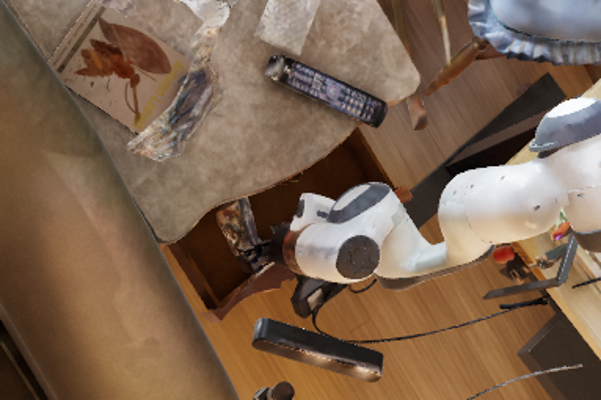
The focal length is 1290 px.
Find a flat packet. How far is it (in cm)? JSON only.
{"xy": [289, 25], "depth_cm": 215.1}
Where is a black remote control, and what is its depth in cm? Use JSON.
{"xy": [372, 112], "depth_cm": 218.2}
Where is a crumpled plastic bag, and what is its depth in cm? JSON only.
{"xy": [215, 10], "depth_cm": 204.2}
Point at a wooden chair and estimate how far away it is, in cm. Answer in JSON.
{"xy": [460, 60], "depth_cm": 261.8}
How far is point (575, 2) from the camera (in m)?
2.47
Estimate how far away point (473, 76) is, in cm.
290.0
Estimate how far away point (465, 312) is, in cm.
283.5
